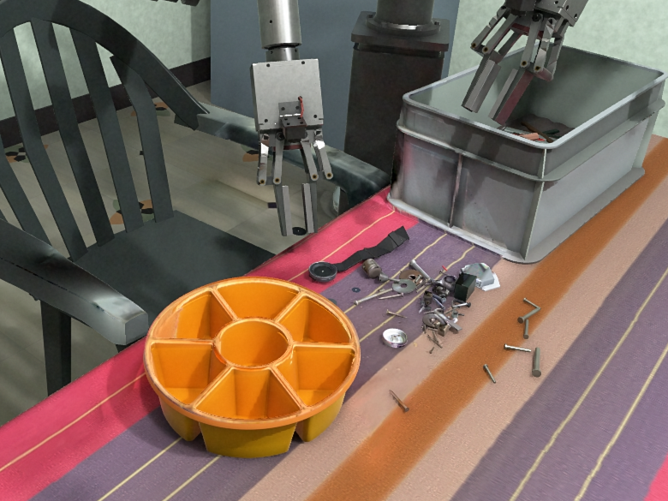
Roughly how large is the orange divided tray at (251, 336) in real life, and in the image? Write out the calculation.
Actual size: about 20.8 cm
Edges: (161, 406), (350, 321)
Apparent size = sqrt((350 - 161)^2 + (406 - 321)^2) = 207 px
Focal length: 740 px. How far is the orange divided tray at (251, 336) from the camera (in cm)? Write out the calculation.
Distance = focal length * actual size / apparent size = 740 * 20.8 / 207 = 74.4 cm
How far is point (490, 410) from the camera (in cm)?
73.4
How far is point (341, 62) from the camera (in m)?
2.668
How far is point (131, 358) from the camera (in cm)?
77.3
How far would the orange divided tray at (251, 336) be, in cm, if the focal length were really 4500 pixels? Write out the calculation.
Distance = focal length * actual size / apparent size = 4500 * 20.8 / 207 = 452.2 cm
